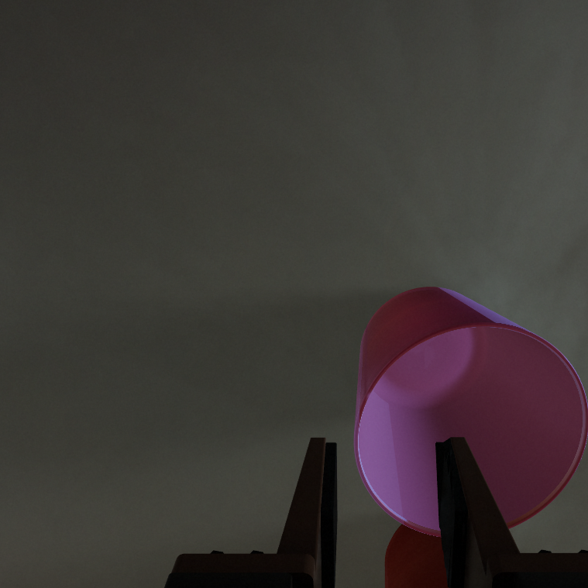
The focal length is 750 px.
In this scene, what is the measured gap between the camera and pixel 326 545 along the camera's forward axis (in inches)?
6.75

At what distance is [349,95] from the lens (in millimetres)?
283

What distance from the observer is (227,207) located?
294mm

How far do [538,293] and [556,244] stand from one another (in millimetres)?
21

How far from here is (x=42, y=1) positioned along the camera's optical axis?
0.273 metres

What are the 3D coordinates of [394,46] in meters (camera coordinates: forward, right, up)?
(0.278, 0.037, 0.091)

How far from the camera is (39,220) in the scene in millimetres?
294

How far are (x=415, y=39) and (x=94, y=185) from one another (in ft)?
0.430

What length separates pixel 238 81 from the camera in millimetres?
281

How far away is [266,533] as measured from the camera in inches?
13.15

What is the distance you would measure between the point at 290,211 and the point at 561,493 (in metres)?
0.180

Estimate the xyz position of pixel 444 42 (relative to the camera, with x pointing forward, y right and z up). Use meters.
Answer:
(0.278, 0.056, 0.093)

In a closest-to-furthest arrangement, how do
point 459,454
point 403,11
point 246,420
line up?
point 459,454 → point 403,11 → point 246,420

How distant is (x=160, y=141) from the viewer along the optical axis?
0.286 m

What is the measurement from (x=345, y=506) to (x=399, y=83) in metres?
0.182

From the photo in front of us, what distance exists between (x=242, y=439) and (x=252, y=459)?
0.034ft

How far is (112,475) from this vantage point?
32.4cm

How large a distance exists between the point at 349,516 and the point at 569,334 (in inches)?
5.00

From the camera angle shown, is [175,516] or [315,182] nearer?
[315,182]

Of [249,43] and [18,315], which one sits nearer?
[249,43]

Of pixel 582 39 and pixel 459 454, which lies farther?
pixel 582 39

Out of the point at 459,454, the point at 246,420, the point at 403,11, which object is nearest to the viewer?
the point at 459,454

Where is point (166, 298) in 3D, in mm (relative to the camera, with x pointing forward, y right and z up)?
(303, -50, -2)
